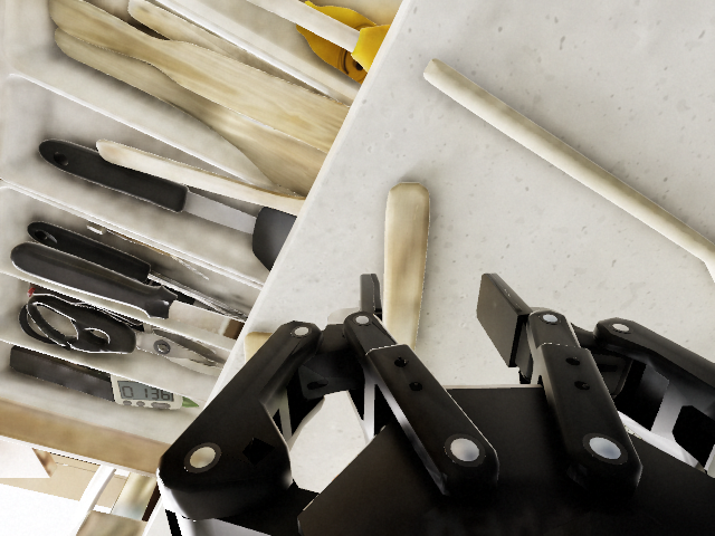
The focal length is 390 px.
I'm the arm. In my wrist camera, how far is the kitchen shears seen at (85, 322) above or below where I'm pointing? [m] Reply in plain English. In the gripper's frame, the kitchen shears seen at (85, 322)'s up/down displacement from the approach line is 0.132 meters down.
How much should the claw move across and up or down to aim at the pale wooden spoon seen at (562, 160)? [m] Reply in plain English. Aiming the tool tip at the pale wooden spoon seen at (562, 160) without moving forward requires 0.073 meters right and 0.050 meters up.
tcp to the surface at (31, 8) along the approach axis, how far
[m] Reply in plain English. The gripper's remaining advance to be level with the surface at (31, 8) is 0.177 meters.
Please state the horizontal and vertical adjustment that aligns the gripper's axis with the surface at (9, 42). [m] Reply in plain English. To aim the arm at the surface at (9, 42), jog it 0.269 meters left and 0.116 meters up.
Horizontal alignment with the kitchen shears seen at (85, 322) requires moving which way, left or right? Reply in plain English. The lateral correction needed for the kitchen shears seen at (85, 322) is to the left.
Relative to the gripper, is the surface at (31, 8) on the left? Write 1 for yes and 0 for no. 1
How would the gripper need to translate, in its own coordinates, for its tips to touch the surface at (333, 15)? [m] Reply in plain English. Using the gripper's own axes, the move from the fingertips to the surface at (333, 15) is 0.044 meters left, 0.139 meters up and 0.190 meters forward.
